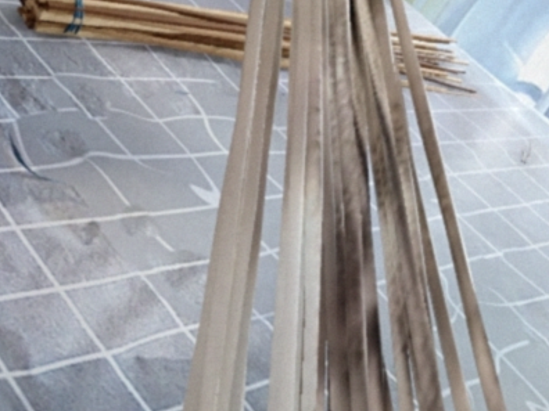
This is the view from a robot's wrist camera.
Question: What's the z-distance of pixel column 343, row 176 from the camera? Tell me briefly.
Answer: 26.4 centimeters or so.

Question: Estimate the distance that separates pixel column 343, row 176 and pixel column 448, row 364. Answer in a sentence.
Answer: The distance is about 5.5 centimeters.

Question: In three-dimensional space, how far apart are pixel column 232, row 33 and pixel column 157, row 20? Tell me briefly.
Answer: Just about 7.0 centimeters.

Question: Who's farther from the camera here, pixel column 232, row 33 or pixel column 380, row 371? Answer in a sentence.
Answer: That would be pixel column 232, row 33.

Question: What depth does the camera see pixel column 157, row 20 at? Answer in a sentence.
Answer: It's about 73.1 centimeters away.

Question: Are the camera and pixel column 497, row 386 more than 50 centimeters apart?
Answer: no

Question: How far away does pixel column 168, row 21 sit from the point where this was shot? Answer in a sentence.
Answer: That's 73.8 centimeters.

